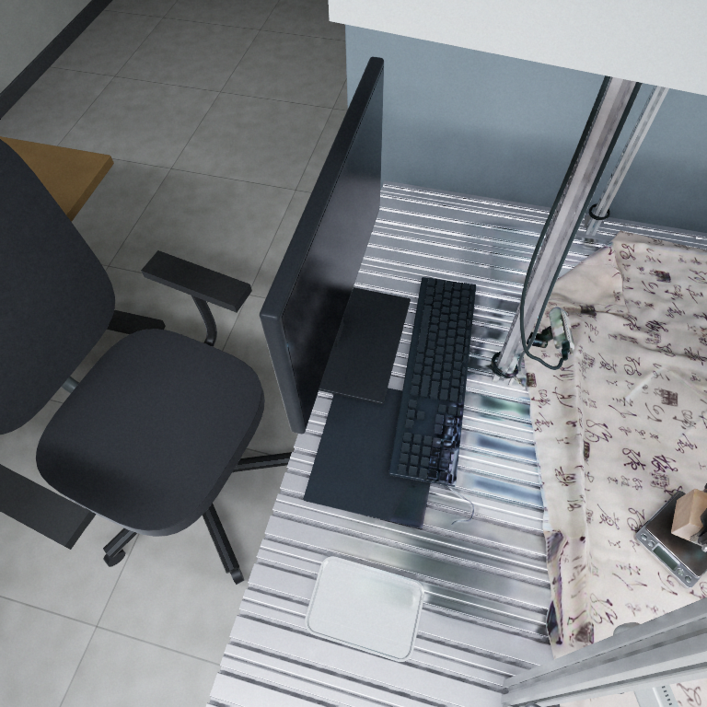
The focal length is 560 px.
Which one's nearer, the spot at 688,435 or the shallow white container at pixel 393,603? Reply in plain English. Comparing the spot at 688,435 and the shallow white container at pixel 393,603, the smaller distance from the camera belongs to the shallow white container at pixel 393,603.
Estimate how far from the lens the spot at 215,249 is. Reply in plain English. The range from the camera to the spot at 215,249 is 2290 millimetres.
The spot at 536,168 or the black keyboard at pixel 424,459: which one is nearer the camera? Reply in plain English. Of the spot at 536,168 and the black keyboard at pixel 424,459, the shallower in depth is the black keyboard at pixel 424,459.
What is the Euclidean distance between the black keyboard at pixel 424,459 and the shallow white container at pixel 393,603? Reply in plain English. In the real scene, the black keyboard at pixel 424,459 and the shallow white container at pixel 393,603 are separated by 239 millimetres, point to point.
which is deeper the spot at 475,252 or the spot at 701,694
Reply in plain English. Between the spot at 475,252 and the spot at 701,694, the one lying at greater depth is the spot at 475,252.
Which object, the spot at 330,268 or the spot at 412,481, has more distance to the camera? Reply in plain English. Of the pair the spot at 330,268 and the spot at 412,481, the one farther out is the spot at 412,481.
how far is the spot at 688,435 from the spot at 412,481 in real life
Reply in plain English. The spot at 412,481 and the spot at 688,435 sit about 514 millimetres from each other.
